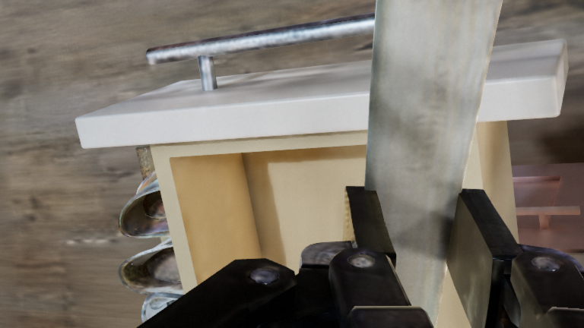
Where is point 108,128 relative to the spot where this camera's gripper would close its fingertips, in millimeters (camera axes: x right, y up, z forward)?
(-128, 34, 198)

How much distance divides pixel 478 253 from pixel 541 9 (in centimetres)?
97.7

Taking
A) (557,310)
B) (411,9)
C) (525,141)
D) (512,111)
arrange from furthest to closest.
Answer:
(525,141), (512,111), (411,9), (557,310)

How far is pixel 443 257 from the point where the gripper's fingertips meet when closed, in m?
0.013

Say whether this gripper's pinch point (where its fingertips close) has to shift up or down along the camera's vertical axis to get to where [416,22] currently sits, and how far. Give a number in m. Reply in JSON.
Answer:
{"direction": "up", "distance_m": 0.044}

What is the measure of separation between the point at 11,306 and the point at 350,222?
70.77 inches

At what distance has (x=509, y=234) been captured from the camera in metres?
0.144

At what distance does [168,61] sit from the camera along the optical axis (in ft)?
1.333

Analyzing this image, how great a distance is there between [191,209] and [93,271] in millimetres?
1283

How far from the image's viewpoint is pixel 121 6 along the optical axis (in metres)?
1.344

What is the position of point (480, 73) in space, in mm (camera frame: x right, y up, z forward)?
(40, 19, 147)

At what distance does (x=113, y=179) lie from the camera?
1.485 meters

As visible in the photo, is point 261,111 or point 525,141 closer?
point 261,111

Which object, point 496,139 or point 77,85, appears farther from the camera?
point 77,85

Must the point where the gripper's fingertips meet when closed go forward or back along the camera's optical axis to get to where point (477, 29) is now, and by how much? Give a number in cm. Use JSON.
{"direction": "back", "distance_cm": 3.1}

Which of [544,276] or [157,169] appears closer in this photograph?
[544,276]

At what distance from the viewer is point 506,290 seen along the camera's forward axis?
13.2cm

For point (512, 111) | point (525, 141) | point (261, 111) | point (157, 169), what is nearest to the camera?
point (512, 111)

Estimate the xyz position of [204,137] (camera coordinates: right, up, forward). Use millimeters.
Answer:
(-45, 13, 348)

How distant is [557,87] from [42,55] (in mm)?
1365

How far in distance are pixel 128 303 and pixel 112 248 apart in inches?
5.36

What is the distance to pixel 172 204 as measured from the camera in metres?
0.388

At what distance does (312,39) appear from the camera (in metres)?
0.363

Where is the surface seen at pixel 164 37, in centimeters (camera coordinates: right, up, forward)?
(-24.6, 24.4, 132.3)

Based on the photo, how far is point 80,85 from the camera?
56.90 inches

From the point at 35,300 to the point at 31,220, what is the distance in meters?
0.222

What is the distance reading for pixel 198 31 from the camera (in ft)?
4.223
